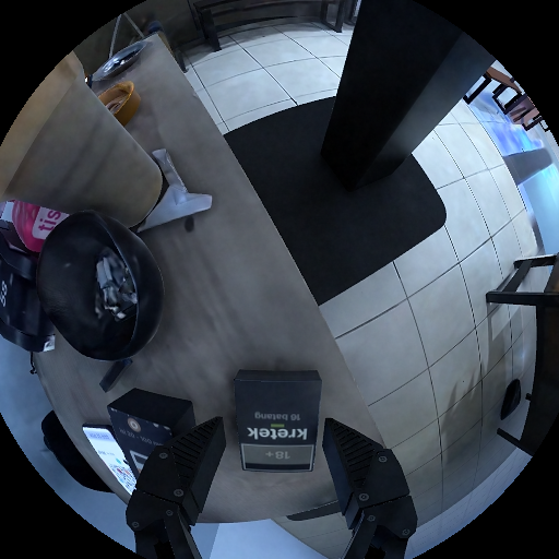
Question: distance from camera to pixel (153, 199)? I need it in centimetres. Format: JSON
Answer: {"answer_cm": 13.6}

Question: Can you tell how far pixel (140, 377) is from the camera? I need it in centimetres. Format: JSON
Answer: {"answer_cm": 13.9}

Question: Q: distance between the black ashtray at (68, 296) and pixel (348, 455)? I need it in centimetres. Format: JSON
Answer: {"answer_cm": 21.0}

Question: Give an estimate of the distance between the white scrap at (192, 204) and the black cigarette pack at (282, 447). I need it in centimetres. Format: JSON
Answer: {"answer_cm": 18.4}

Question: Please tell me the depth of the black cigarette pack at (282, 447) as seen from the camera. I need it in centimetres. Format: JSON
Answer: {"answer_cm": 11.7}

